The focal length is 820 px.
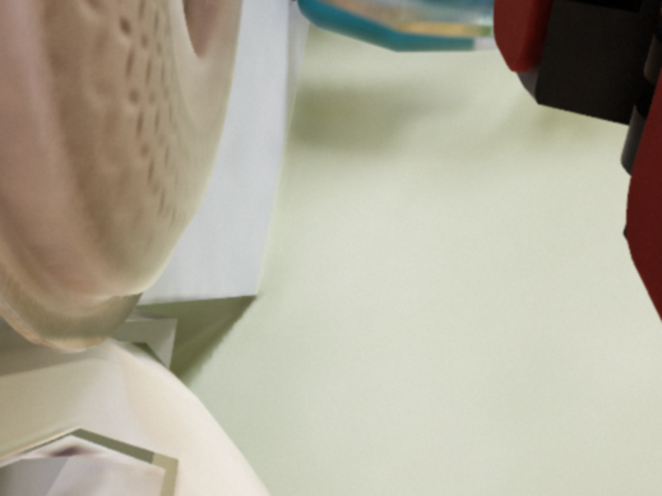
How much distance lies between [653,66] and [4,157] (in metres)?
0.105

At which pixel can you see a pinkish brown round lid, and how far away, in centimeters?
(125, 43), 15.1 centimeters

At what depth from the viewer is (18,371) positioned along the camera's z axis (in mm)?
227

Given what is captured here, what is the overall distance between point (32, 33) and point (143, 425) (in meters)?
0.197

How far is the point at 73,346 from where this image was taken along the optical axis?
0.199 metres

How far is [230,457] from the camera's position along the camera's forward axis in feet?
1.287

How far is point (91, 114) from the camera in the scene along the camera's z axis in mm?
150

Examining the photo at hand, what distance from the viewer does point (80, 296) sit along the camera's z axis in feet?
0.665

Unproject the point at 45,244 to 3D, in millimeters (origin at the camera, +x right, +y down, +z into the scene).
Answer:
(-58, -1, 163)

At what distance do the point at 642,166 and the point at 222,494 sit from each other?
0.955 ft

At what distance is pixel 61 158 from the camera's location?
148 mm

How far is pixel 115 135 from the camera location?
16.0 cm

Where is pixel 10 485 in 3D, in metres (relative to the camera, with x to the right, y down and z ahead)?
(-0.120, 0.089, 0.302)

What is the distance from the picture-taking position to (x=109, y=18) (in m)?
0.144

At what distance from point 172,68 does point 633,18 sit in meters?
0.099
